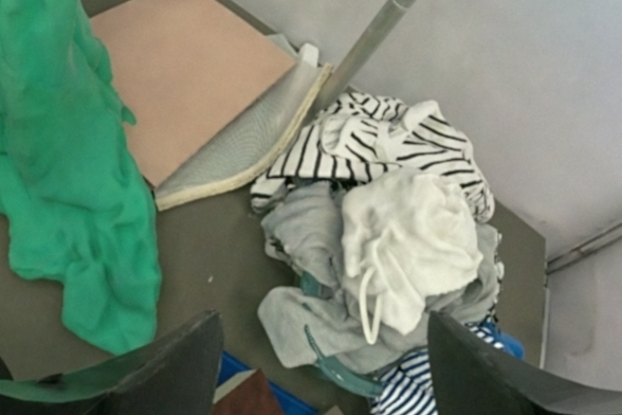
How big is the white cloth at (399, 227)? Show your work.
Real span ≈ 12.3 cm
Edge pixels: (380, 175), (425, 299)
Apparent span = √((425 − 380)² + (299 − 175)²) = 132 px
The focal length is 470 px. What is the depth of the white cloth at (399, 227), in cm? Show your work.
Depth = focal length × real span ÷ apparent span = 470 × 12.3 ÷ 132 = 43.8 cm
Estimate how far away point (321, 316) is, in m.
0.404
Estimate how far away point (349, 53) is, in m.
0.495
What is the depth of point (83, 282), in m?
0.363
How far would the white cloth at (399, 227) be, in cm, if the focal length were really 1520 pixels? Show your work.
Depth = focal length × real span ÷ apparent span = 1520 × 12.3 ÷ 132 = 141.6 cm
